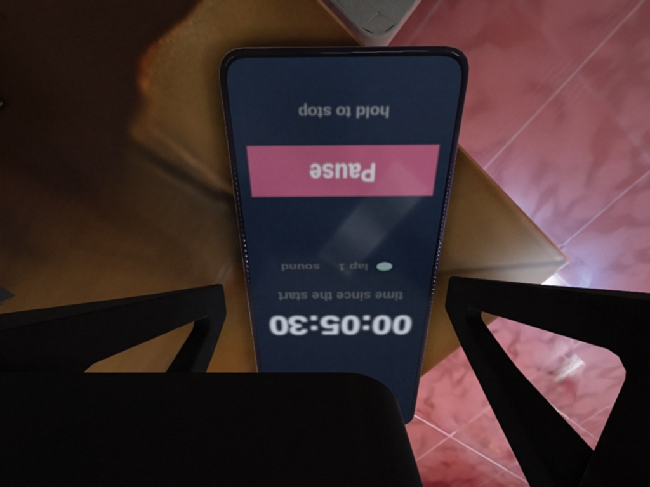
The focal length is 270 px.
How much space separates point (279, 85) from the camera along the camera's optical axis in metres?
0.083

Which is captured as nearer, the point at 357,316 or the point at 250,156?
the point at 250,156

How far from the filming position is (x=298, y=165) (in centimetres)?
9.1

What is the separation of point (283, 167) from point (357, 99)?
3.2 centimetres

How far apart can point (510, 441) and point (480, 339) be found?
0.088 ft

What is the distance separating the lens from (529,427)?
2.67 inches

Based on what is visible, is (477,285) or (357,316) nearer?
(477,285)

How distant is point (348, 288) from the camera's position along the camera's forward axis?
4.28 inches

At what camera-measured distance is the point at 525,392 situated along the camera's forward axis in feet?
0.245

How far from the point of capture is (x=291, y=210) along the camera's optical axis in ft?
0.318

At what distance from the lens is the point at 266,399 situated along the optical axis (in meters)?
0.025

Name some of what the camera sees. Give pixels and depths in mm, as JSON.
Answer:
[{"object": "black phone", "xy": [350, 277], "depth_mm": 107}]

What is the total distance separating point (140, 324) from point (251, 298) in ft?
0.169

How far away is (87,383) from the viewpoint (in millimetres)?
26

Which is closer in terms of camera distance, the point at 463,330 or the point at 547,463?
the point at 547,463

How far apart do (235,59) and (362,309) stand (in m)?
0.099

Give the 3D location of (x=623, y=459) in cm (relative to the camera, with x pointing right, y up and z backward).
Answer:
(5.2, -3.8, -4.6)

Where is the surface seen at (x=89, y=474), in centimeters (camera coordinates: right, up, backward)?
(-1.8, -1.7, -2.0)
